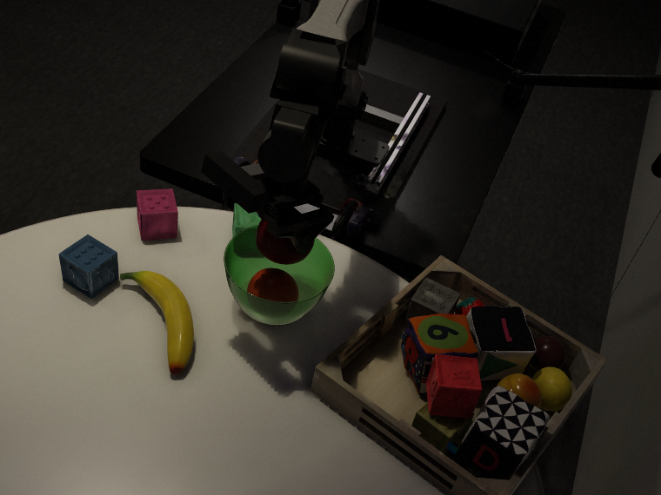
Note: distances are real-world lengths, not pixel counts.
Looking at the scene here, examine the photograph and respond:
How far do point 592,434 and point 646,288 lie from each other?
0.46 m

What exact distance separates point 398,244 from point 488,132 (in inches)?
17.08

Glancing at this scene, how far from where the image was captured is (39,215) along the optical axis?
273.7 centimetres

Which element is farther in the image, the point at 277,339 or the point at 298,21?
the point at 298,21

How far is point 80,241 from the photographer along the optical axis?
1.13 metres

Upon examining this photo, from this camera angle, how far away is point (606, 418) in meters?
2.20

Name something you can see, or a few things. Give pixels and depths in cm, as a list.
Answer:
- red cube (453,384): 97.1 cm
- yellow toy banana (182,331): 106.3 cm
- patterned cube (490,450): 96.0 cm
- pink cube (161,218): 120.2 cm

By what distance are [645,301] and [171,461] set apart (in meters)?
1.72

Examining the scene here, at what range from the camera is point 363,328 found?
3.571 feet

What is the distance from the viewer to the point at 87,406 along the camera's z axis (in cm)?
100.0

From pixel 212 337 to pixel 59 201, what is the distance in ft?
6.16

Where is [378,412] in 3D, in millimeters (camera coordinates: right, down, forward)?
(60, 204, 993)

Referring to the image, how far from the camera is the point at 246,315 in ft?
3.76

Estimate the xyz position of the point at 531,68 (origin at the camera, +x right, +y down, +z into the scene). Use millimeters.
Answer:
(478, -426, 1930)

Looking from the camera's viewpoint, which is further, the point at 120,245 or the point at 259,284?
the point at 120,245

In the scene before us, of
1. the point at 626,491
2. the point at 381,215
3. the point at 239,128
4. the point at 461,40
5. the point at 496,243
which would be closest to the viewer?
the point at 381,215

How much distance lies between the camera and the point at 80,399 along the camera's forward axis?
1006 mm

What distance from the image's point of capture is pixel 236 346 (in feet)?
3.62
